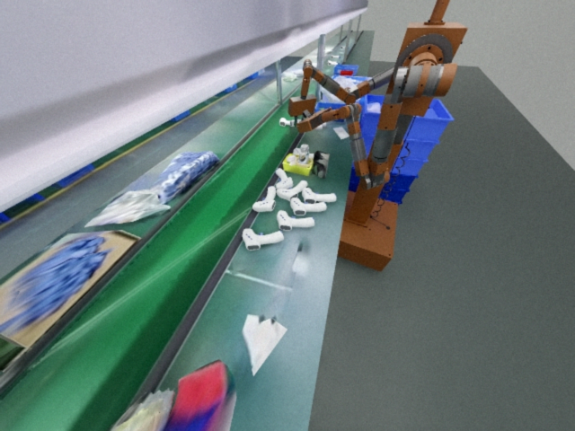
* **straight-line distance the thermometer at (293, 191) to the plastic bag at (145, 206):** 25.1 inches
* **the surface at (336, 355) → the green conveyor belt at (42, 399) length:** 45.5 inches
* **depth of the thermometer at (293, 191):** 33.2 inches
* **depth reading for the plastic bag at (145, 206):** 31.1 inches
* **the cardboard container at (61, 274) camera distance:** 24.3 inches
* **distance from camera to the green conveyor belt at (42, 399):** 17.4 inches
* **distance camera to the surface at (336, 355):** 43.1 inches
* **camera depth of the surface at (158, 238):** 29.5 inches
